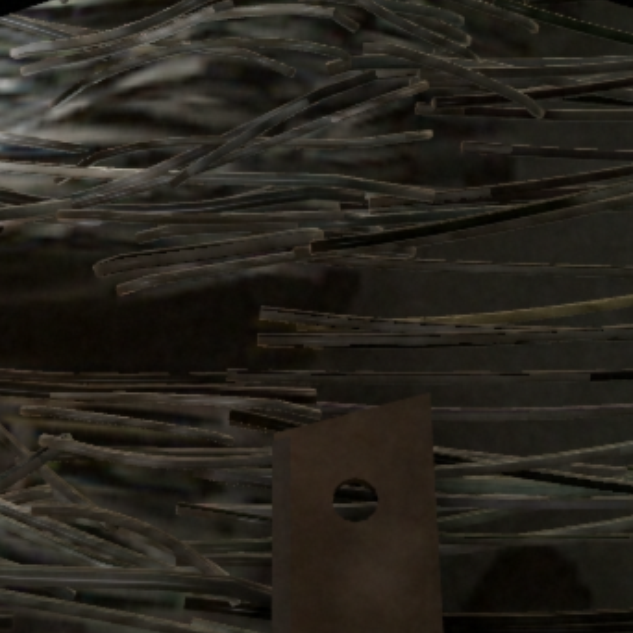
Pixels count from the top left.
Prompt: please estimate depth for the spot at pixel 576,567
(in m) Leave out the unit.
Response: 0.16

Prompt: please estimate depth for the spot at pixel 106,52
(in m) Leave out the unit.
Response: 0.17

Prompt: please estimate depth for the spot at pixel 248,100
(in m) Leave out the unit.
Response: 0.17

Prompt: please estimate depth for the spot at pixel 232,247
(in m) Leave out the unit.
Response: 0.16

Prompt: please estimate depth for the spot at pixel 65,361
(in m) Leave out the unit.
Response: 0.16

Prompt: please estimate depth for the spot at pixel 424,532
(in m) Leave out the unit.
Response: 0.13

